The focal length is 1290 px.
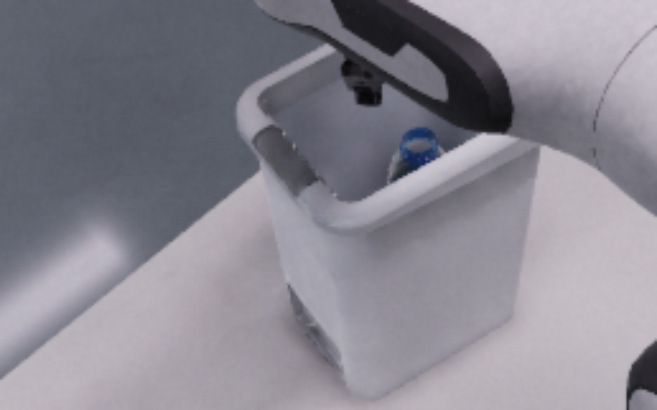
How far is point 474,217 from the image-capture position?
118.6cm

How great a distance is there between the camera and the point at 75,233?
2.448 metres

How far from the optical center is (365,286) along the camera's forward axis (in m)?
1.162

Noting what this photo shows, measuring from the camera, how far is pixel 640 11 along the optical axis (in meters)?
0.632

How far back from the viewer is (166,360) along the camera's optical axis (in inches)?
54.50

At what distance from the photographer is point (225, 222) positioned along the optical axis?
149.3 centimetres

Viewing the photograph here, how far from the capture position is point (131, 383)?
4.494ft

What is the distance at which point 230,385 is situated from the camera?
4.461 ft

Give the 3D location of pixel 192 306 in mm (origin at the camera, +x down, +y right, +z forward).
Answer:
(113, -151, 1425)

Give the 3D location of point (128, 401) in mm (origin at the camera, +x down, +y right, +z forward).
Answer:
(208, -213, 1356)

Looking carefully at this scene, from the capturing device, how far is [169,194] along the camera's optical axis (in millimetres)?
2489
